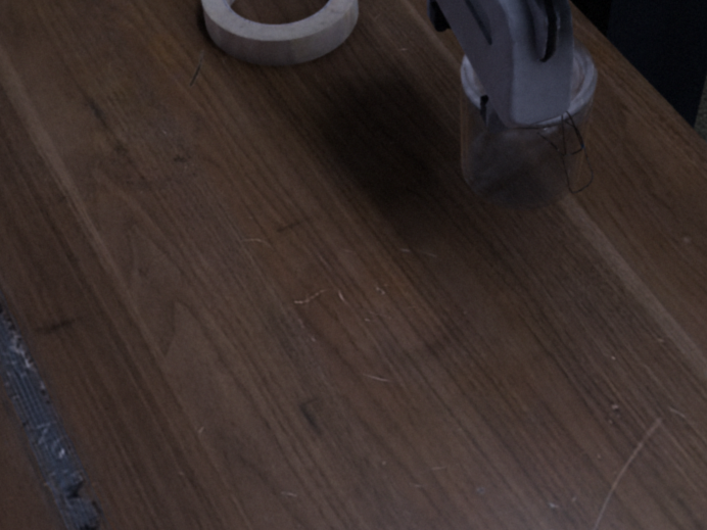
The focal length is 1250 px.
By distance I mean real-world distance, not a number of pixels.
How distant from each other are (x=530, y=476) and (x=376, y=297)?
0.15 metres

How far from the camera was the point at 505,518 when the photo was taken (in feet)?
2.20

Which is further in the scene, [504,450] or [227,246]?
[227,246]

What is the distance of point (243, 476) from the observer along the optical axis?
2.279 feet

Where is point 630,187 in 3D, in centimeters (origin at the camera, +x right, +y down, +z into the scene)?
(18.2, -5.1, 81.2)

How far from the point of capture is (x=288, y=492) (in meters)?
0.69

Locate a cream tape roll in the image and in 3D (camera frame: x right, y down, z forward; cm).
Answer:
(276, 38), at (-5.4, -15.9, 88.0)

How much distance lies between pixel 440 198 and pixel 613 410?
0.19 m

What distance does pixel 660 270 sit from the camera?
0.77 meters

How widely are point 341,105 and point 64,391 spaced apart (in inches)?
11.01

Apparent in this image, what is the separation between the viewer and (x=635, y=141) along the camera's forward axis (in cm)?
83.7

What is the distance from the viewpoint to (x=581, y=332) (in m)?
0.74

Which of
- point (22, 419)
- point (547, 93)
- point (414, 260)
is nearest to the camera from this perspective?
point (547, 93)

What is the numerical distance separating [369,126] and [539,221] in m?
0.14

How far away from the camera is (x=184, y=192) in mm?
827

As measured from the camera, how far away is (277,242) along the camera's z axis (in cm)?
79.7

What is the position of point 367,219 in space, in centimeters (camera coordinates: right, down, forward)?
(0.9, -3.0, 80.6)

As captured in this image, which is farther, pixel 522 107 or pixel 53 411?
pixel 53 411
